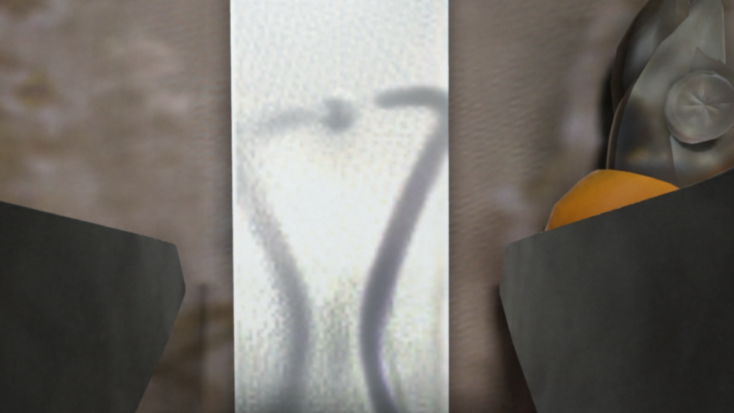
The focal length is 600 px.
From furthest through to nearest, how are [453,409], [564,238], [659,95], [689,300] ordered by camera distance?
[453,409] > [659,95] > [564,238] > [689,300]

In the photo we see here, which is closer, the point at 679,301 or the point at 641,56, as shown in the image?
the point at 679,301

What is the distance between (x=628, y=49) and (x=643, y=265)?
0.230 ft

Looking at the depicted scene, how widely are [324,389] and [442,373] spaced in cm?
2.5

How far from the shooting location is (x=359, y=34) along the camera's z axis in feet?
0.41

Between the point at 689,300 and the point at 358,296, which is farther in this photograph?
the point at 358,296

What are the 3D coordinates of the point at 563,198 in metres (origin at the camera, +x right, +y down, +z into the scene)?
(0.038, -0.002, 0.118)

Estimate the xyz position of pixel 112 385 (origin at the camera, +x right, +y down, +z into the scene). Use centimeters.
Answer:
(-3.6, 2.5, 8.6)

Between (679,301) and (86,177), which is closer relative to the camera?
(679,301)

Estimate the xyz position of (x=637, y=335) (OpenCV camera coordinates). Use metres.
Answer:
(0.028, 0.013, 0.061)

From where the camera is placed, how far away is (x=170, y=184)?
13.1cm

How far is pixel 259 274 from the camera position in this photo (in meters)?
0.12

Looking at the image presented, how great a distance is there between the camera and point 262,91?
0.12 meters

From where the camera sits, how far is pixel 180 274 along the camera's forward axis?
0.11 metres

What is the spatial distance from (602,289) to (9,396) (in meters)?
0.07

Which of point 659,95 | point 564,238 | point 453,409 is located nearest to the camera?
point 564,238

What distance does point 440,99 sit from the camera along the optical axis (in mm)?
126

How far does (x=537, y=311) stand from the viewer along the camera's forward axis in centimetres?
9.2

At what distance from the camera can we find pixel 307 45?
4.88 inches

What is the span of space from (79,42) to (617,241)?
4.62 inches

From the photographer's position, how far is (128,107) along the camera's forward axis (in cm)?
13.1

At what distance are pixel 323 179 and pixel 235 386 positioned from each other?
47 millimetres

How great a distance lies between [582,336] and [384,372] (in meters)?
0.06
